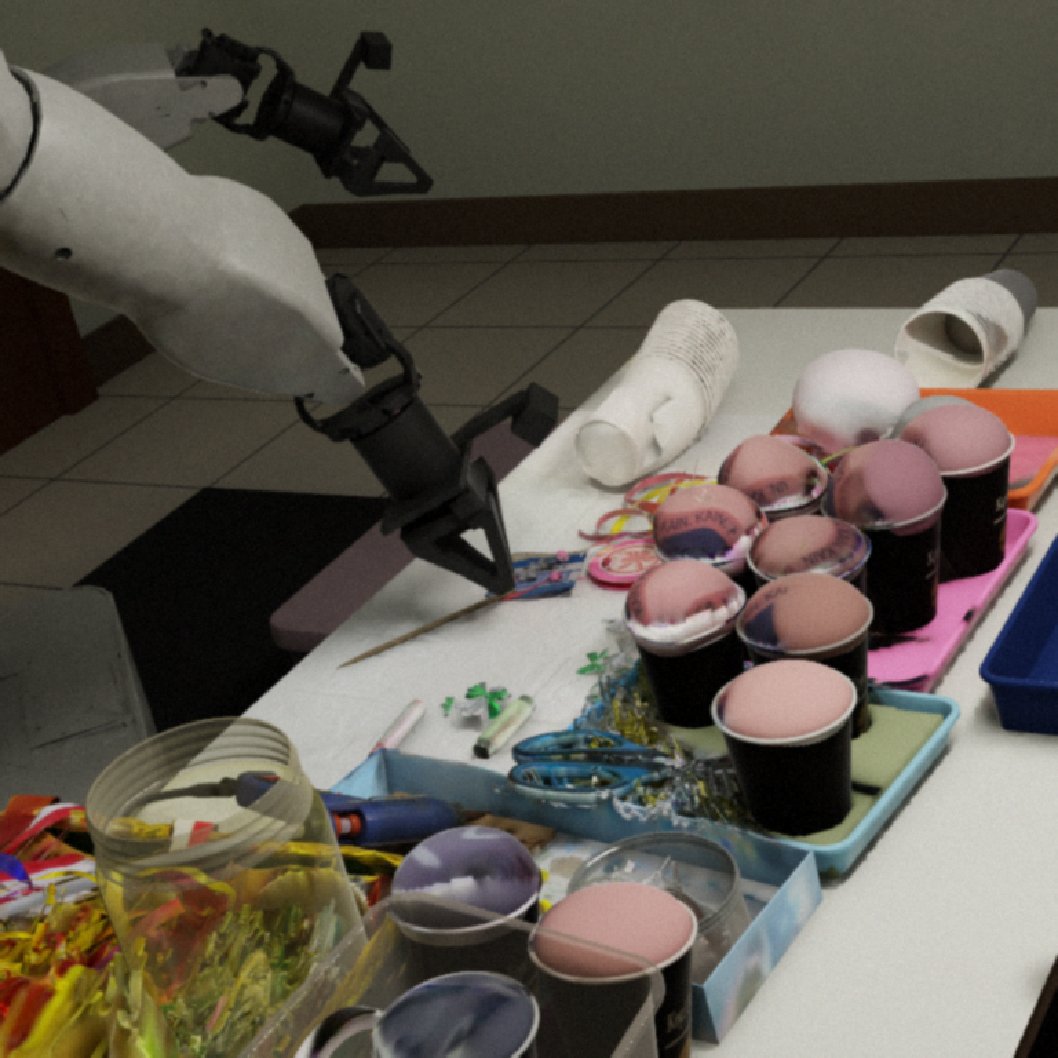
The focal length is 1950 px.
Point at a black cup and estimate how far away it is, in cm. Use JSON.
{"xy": [809, 774], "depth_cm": 105.3}
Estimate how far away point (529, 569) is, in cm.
146.5
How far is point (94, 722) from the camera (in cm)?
169.0
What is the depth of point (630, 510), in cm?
150.3
